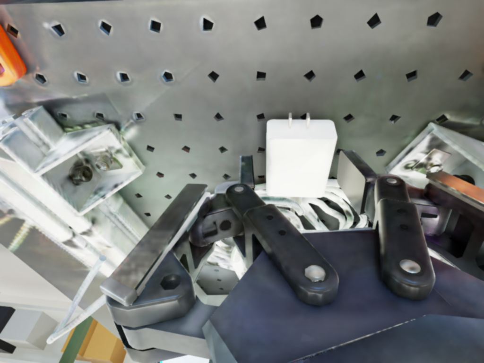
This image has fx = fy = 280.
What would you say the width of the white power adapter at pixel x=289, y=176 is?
3.7 cm.

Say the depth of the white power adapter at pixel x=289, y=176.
17.0 cm.

